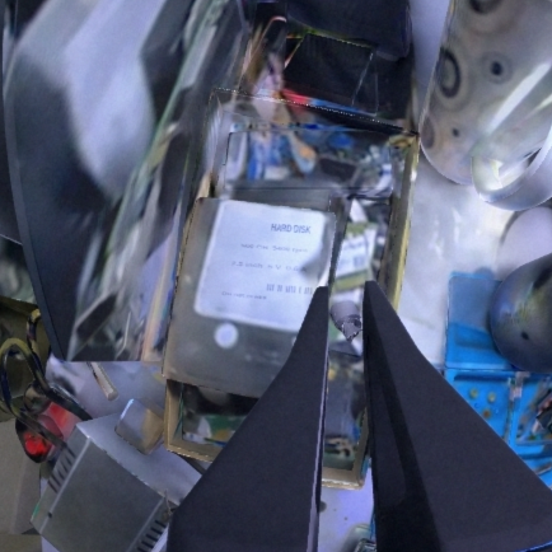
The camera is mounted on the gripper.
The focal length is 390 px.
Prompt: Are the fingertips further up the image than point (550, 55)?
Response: no

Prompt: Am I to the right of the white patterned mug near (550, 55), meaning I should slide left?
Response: no

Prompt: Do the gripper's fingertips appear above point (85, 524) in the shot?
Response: yes

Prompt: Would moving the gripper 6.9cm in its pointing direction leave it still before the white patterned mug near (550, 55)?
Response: no

